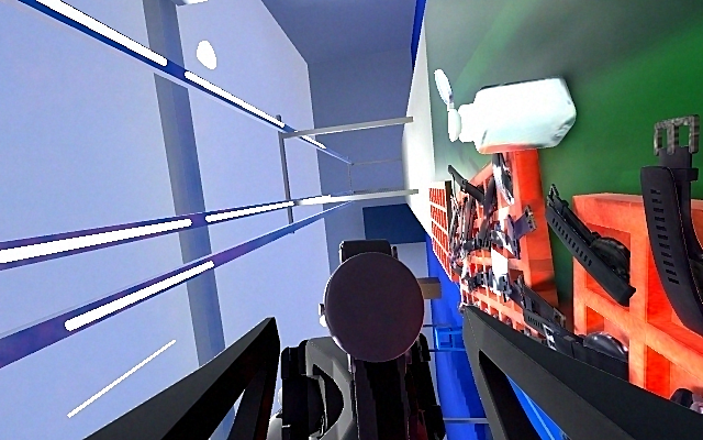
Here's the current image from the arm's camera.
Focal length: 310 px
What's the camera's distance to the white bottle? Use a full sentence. The white bottle lies at roughly 32.5 centimetres from the camera.
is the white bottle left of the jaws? Nope
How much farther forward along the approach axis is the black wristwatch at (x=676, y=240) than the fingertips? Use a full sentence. Along where the gripper points, the separation between its tips and the black wristwatch at (x=676, y=240) is 6.1 centimetres.
